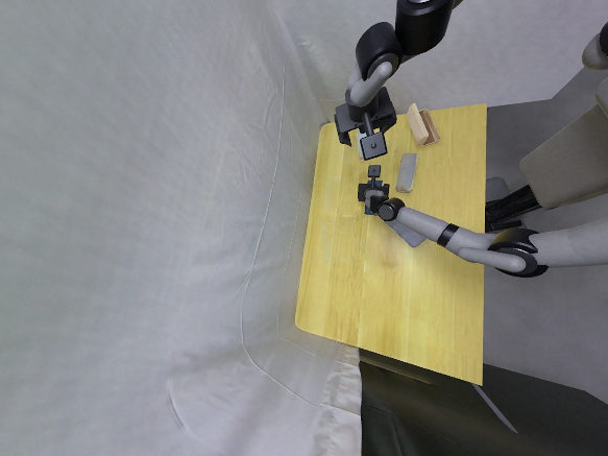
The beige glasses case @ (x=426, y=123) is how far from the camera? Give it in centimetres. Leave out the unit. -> 84.5
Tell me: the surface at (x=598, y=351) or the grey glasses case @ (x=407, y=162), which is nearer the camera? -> grey glasses case @ (x=407, y=162)
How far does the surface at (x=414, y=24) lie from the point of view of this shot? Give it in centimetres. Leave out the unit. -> 24.4
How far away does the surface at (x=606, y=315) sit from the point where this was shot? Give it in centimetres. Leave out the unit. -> 108.0
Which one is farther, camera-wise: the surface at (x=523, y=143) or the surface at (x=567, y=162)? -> surface at (x=523, y=143)
